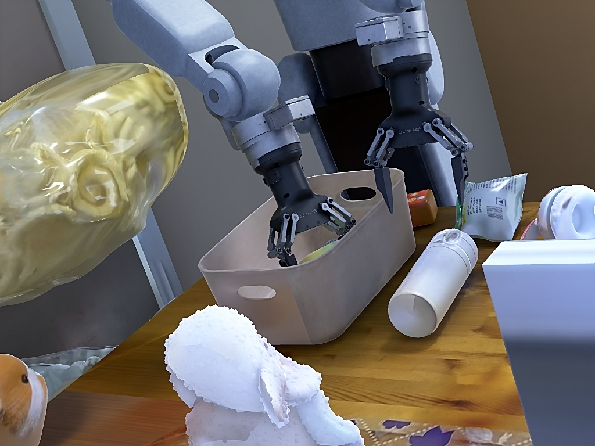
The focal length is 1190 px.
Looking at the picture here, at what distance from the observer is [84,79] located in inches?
75.74

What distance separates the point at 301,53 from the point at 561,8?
4.259 feet

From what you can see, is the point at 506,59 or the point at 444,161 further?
the point at 506,59

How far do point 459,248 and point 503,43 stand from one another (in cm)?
187.9

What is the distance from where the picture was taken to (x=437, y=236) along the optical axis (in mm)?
1553

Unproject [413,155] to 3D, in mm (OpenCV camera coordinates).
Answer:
(201, -116, 2055)

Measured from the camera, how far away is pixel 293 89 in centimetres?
203.5

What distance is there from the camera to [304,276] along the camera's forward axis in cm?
146.7

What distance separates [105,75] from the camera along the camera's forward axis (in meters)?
1.94

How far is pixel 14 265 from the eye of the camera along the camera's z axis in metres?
1.79

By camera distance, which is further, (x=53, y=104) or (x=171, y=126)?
(x=171, y=126)

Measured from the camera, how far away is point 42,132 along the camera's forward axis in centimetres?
184.2

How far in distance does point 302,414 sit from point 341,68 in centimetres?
93.6

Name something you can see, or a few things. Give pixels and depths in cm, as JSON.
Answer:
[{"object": "white thermos bottle", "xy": [431, 293], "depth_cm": 142.9}]

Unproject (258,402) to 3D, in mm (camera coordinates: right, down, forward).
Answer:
(-37, 173, 1141)

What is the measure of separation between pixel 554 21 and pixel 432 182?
4.118 feet

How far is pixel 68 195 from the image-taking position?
5.905 ft

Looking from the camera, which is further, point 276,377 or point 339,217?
point 339,217
